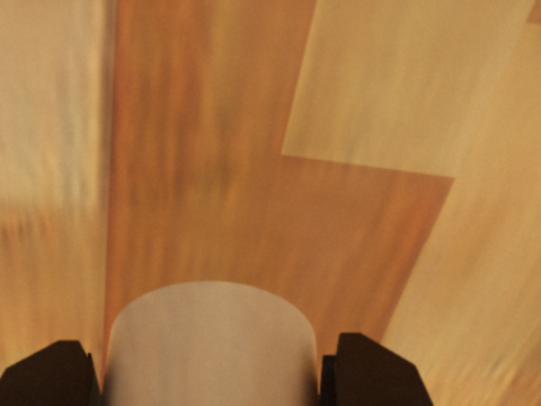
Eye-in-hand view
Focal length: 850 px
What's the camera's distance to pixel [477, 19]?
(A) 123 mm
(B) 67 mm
(A) 123 mm

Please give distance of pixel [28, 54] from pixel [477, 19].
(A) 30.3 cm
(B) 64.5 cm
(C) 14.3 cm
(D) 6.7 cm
(D) 6.7 cm

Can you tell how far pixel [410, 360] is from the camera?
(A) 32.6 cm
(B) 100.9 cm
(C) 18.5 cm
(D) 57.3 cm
(C) 18.5 cm

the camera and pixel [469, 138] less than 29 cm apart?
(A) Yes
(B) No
(A) Yes

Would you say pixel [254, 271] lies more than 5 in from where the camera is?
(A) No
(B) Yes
(B) Yes

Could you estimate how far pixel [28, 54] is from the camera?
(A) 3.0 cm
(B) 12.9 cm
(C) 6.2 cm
(B) 12.9 cm

